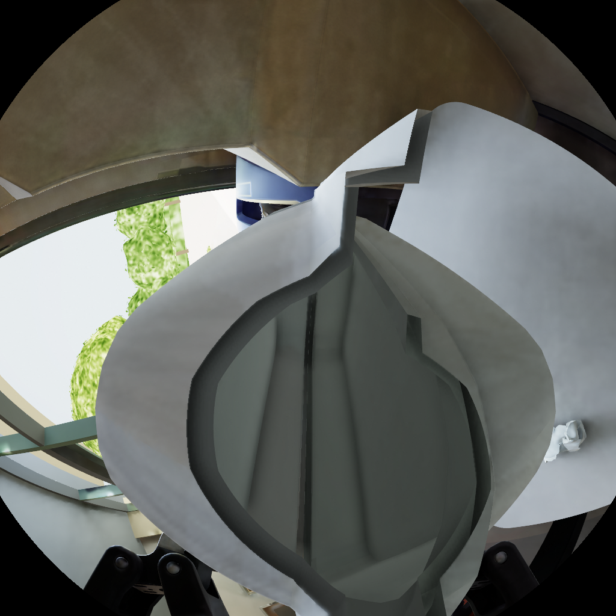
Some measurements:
Input: Depth to the container at (414,447), please. Reply in plain English.
Output: 6.9 centimeters or so.
Input: Depth to the point at (346,405), please. Reply in plain English.
Output: 17.5 centimeters or so.
Input: Depth to the point at (277,110), please. Reply in plain English.
Output: 17.8 centimeters or so.
Input: Depth to the point at (52,214), please. Reply in plain English.
Output: 43.8 centimeters or so.
Input: Depth to the point at (412,63), please. Reply in plain English.
Output: 16.6 centimeters or so.
